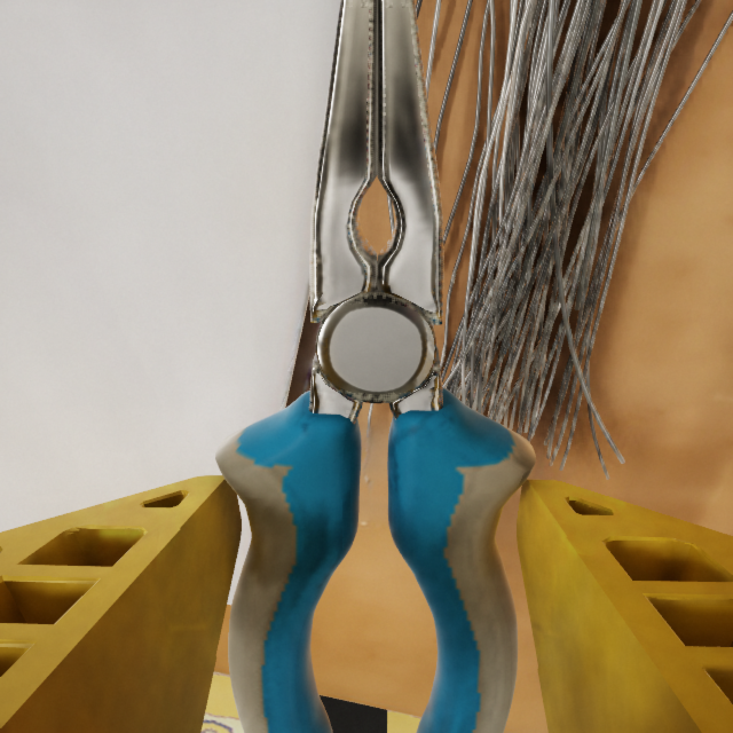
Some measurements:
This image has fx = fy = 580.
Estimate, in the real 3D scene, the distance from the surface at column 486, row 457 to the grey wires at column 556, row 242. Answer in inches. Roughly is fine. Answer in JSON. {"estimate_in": 2}
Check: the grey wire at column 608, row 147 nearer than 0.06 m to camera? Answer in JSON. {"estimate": false}
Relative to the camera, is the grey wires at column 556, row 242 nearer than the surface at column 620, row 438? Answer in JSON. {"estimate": true}
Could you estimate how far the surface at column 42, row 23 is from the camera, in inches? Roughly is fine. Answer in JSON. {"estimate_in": 4}
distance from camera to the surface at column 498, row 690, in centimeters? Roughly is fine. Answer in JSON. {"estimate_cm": 11}
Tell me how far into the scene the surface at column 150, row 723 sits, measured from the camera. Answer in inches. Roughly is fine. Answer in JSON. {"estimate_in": 3}
